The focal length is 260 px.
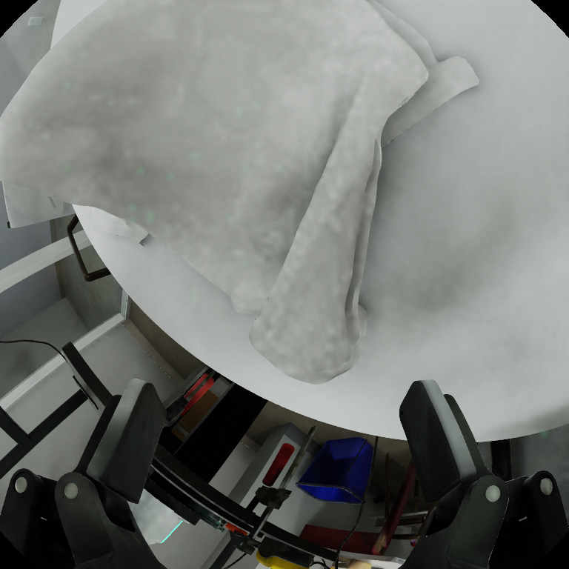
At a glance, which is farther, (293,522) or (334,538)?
(293,522)

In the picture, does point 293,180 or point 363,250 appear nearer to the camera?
point 363,250

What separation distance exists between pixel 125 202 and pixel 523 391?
27.5 cm

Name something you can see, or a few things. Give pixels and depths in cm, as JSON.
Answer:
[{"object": "white cloth", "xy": [257, 147], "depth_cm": 10.1}]

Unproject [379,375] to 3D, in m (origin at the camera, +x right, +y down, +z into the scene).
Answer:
(0.067, 0.064, 0.166)

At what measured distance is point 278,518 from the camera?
1091mm

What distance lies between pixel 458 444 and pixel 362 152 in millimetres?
92

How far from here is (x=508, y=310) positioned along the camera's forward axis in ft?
0.34

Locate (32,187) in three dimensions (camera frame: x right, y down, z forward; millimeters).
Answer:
(-116, -44, 73)

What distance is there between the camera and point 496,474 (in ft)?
0.70

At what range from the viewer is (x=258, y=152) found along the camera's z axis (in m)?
0.10

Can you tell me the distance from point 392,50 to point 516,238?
102 millimetres

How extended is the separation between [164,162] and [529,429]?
0.31m

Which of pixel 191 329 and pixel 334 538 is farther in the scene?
pixel 334 538

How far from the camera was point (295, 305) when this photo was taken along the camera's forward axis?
97mm

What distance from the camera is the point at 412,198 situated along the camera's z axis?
0.11 m

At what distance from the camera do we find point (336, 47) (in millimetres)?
71

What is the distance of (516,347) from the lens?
10.9cm
